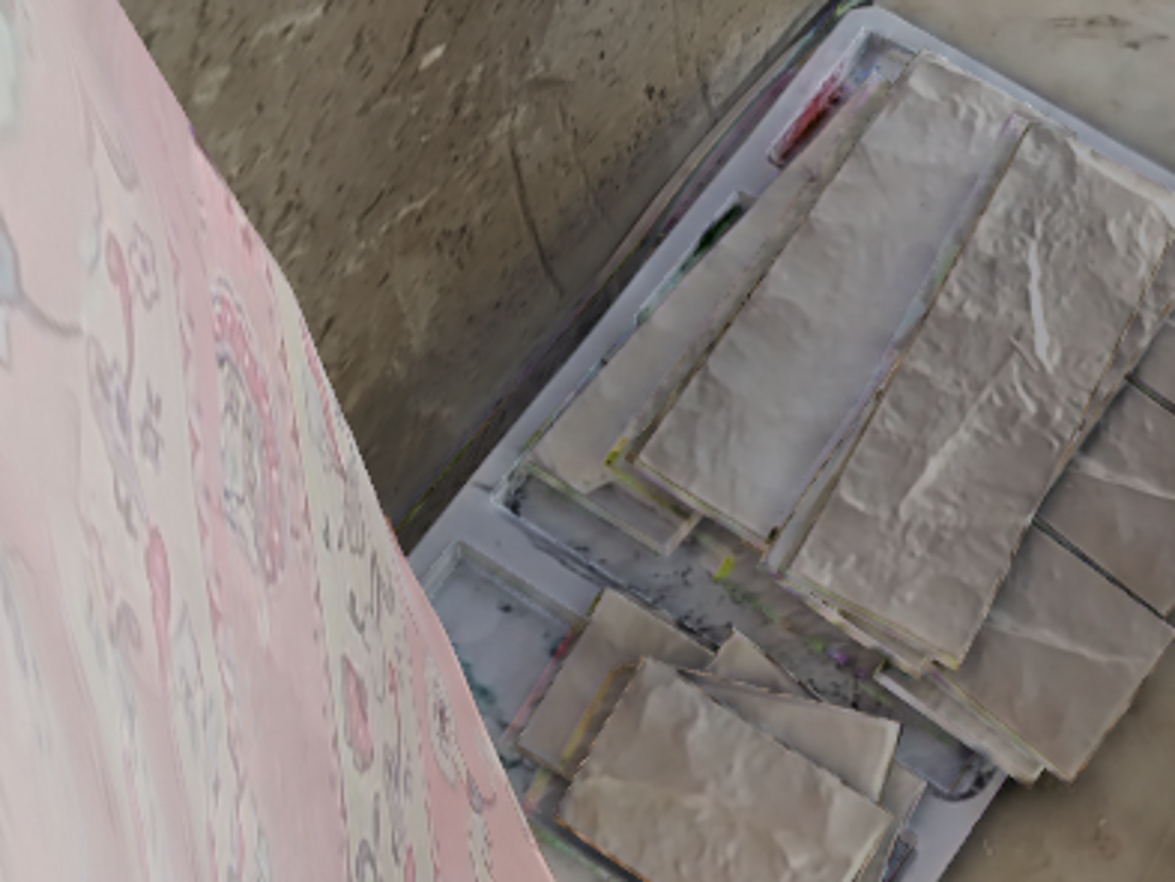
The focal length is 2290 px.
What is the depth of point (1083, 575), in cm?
122.0
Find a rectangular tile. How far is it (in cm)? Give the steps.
Position in the image: (916, 461)
Edges: (903, 350), (1076, 436)
Span in pixels = sqrt((1076 - 903)^2 + (436 - 350)^2) = 193 px
Real span: about 10.3 cm
Distance = focal length * real span / span in pixels = 2290 * 10.3 / 193 = 122.2 cm
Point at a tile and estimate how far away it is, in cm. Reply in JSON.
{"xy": [701, 772], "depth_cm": 116.3}
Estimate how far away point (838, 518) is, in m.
1.183
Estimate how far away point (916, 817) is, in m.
1.193
